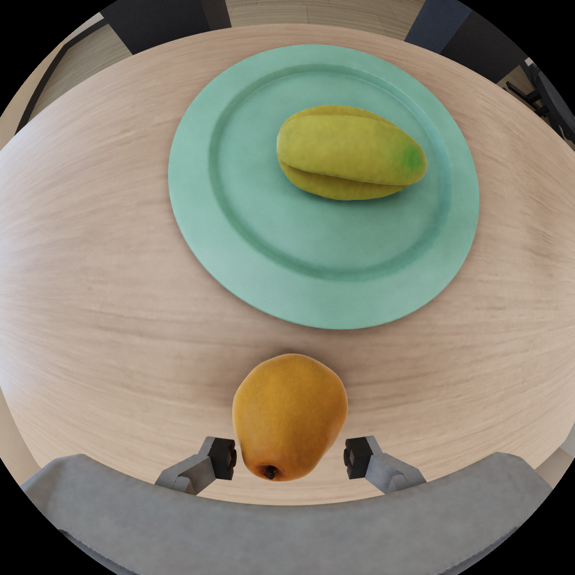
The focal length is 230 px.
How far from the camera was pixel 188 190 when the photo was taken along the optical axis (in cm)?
13.5

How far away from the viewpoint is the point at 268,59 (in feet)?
0.410

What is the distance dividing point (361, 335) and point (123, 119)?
0.294 meters

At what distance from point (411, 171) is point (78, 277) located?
0.274m

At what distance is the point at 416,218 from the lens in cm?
14.5

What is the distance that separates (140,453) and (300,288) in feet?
0.821

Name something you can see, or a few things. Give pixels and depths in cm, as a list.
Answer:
- orange yellow fruit (278, 431): 8.8 cm
- yellow green starfruit (373, 165): 9.2 cm

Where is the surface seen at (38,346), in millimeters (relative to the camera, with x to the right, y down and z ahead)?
(-317, 75, 162)

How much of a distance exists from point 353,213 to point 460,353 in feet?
0.509

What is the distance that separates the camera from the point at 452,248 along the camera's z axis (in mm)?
138

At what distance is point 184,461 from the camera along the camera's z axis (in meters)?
0.075

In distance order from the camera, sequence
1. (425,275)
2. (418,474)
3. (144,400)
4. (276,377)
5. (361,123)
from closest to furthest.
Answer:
(418,474) < (361,123) < (276,377) < (425,275) < (144,400)

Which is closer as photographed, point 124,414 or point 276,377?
point 276,377

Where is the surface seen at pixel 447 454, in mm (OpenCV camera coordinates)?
(186, 194, 170)

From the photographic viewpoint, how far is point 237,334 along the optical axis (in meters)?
0.158

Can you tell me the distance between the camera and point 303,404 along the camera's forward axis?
0.330 ft

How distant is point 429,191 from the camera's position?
0.143 metres

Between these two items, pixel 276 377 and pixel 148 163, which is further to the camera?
pixel 148 163
